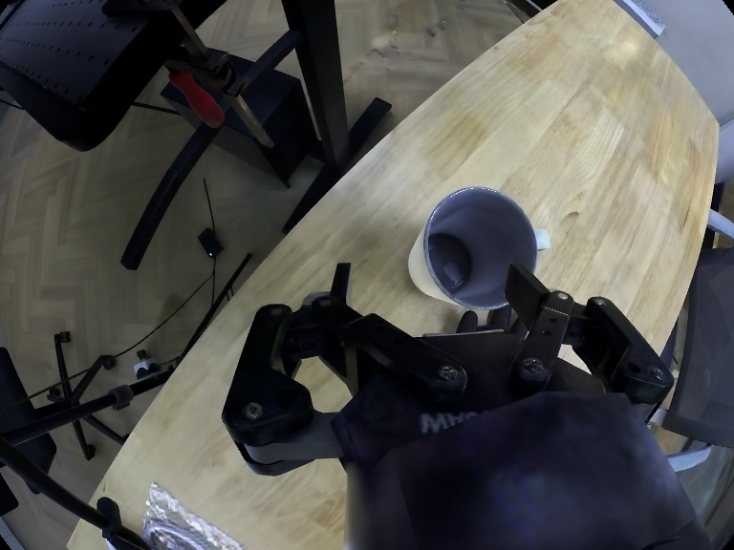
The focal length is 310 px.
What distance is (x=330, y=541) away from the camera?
297 millimetres

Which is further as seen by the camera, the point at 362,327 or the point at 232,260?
the point at 232,260

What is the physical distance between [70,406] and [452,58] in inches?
87.30

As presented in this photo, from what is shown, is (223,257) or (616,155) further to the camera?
(223,257)

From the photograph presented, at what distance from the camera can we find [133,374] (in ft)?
3.164

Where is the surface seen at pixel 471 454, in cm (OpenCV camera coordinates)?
(1.5, 2.6, 3.8)

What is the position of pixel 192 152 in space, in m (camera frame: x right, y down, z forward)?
(-0.228, -0.161, 0.340)

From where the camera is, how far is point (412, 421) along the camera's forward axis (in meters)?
0.069

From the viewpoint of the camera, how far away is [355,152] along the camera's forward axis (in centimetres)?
95.4

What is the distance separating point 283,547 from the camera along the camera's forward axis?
0.295 meters

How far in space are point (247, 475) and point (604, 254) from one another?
534mm

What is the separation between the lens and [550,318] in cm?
9.3

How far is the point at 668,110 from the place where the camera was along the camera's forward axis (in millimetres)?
348

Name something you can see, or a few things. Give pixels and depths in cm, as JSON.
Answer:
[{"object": "power brick", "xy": [208, 239], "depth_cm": 97.2}, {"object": "white mug", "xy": [457, 270], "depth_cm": 31.2}]

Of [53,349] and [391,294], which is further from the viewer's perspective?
[53,349]

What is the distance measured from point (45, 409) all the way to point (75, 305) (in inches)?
20.07

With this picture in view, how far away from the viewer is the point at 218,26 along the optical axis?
3.517 feet

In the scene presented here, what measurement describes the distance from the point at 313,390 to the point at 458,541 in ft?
1.003
